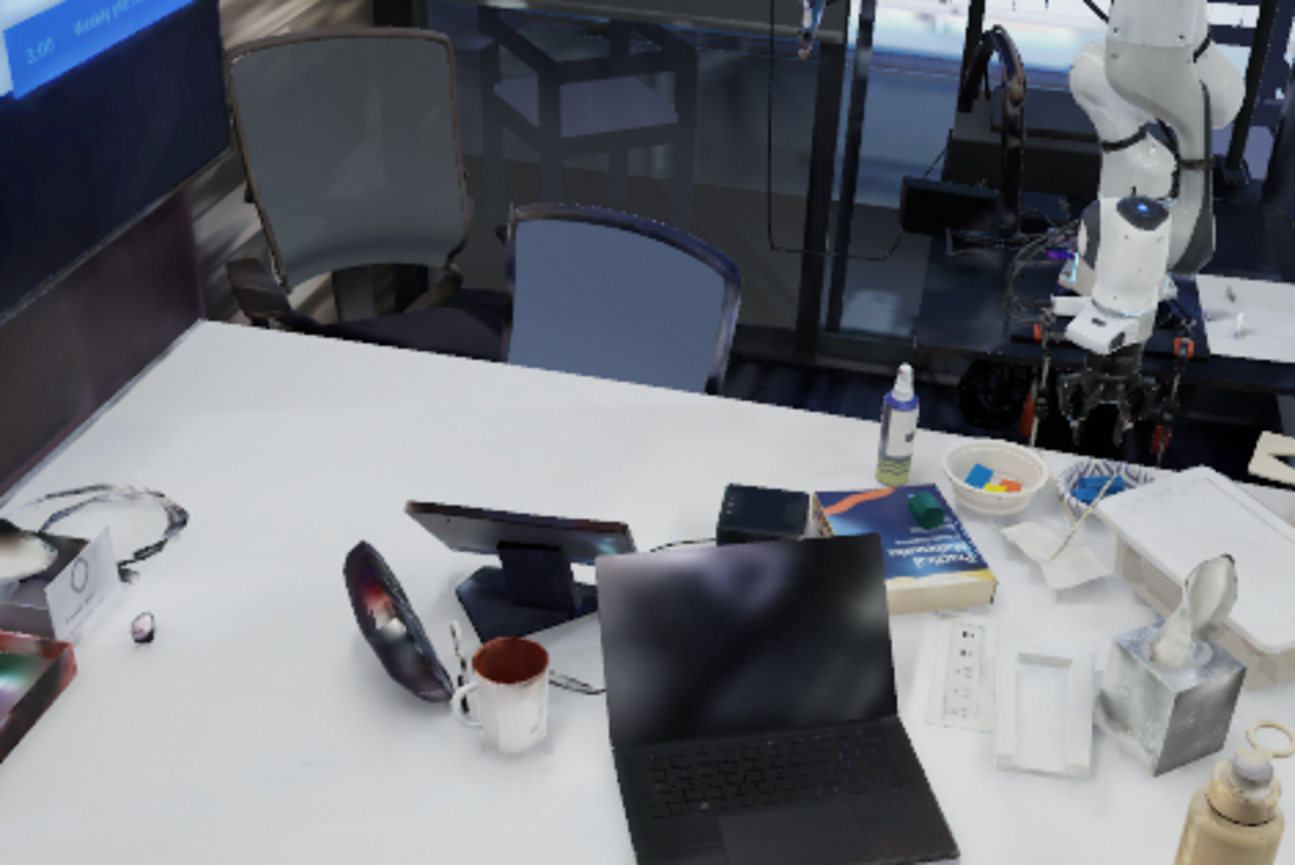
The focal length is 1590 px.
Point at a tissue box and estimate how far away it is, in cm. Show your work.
Location: (1156, 720)
Edge pixels: (1150, 774), (1201, 563)
Apparent size = √((1201 − 1150)² + (774 − 563)²) = 217 px
True size ≈ 25.5 cm
Distance from the camera = focal length × true size / apparent size = 1590 × 25.5 / 217 = 186.8 cm
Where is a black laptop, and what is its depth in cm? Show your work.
Location: (728, 734)
Edge pixels: (609, 730), (896, 691)
Apparent size = √((896 − 609)² + (730 − 691)²) = 290 px
True size ≈ 34.3 cm
Distance from the camera = focal length × true size / apparent size = 1590 × 34.3 / 290 = 188.1 cm
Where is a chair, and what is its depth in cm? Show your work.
Location: (377, 116)
Edge pixels: (244, 194), (465, 194)
Apparent size = 465 − 244 = 221 px
True size ≈ 42.4 cm
Distance from the camera = focal length × true size / apparent size = 1590 × 42.4 / 221 = 305.0 cm
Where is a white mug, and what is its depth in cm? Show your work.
Location: (500, 674)
Edge pixels: (499, 637), (499, 752)
Apparent size = 752 − 637 = 115 px
True size ≈ 12.9 cm
Distance from the camera = focal length × true size / apparent size = 1590 × 12.9 / 115 = 178.4 cm
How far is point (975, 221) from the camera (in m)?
2.742
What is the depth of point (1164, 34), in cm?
198.7
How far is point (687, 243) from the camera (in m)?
2.662
